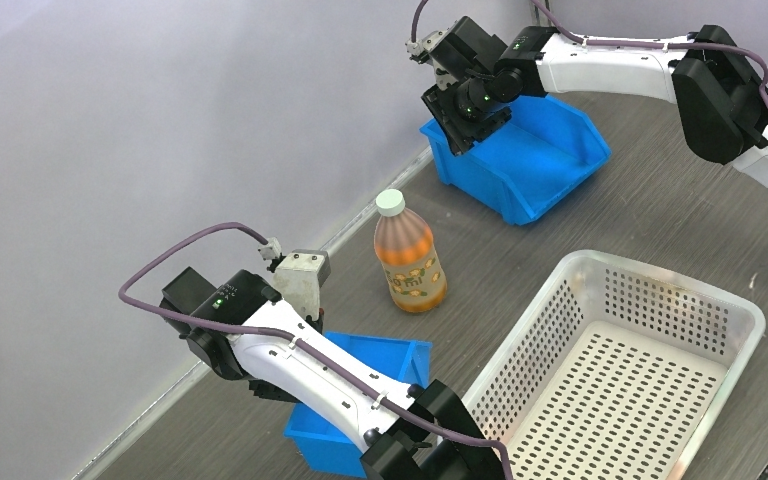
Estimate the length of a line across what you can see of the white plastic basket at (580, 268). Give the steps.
Real span ≈ 26.9 cm
Edge pixels: (517, 321), (706, 434)
Span in the image = √((706 − 517)² + (434 − 321)²) = 220 px
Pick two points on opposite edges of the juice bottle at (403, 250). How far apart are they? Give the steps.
Real span ≈ 7.5 cm
Edge pixels: (380, 258), (432, 241)
Span in the image = √((432 − 380)² + (258 − 241)²) = 55 px
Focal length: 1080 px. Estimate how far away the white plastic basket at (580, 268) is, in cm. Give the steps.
Depth = focal length × real span / span in the image = 1080 × 26.9 / 220 = 132.1 cm
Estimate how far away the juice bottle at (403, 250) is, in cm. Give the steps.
Depth = focal length × real span / span in the image = 1080 × 7.5 / 55 = 147.3 cm
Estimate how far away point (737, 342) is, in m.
1.302
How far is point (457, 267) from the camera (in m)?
1.566
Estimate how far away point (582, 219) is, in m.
1.571
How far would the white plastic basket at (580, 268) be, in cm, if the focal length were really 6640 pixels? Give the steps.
Depth = focal length × real span / span in the image = 6640 × 26.9 / 220 = 811.9 cm
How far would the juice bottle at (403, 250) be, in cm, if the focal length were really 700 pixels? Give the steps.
Depth = focal length × real span / span in the image = 700 × 7.5 / 55 = 95.5 cm
